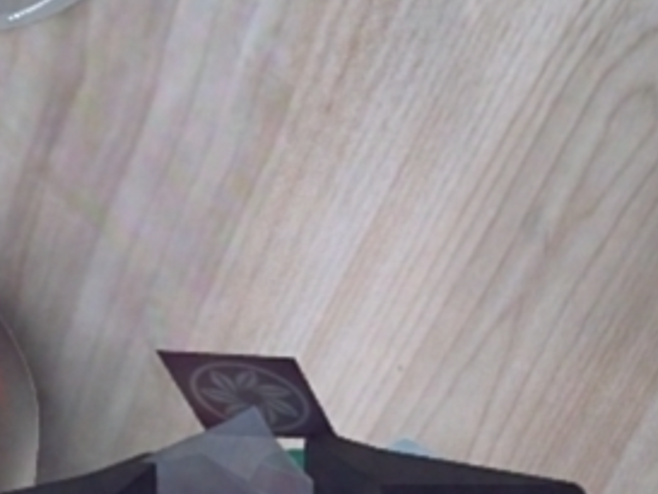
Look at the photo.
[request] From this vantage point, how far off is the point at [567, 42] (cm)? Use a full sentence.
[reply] The distance from the camera to the point at [567, 42] is 29.4 centimetres.
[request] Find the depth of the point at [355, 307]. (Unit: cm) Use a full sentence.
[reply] Relative to the camera, the point at [355, 307] sits at a depth of 30.8 centimetres.
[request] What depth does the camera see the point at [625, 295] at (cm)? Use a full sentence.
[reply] In this image, the depth of the point at [625, 295] is roughly 31.1 centimetres.
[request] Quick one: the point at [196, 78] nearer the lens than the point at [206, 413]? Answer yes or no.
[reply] No
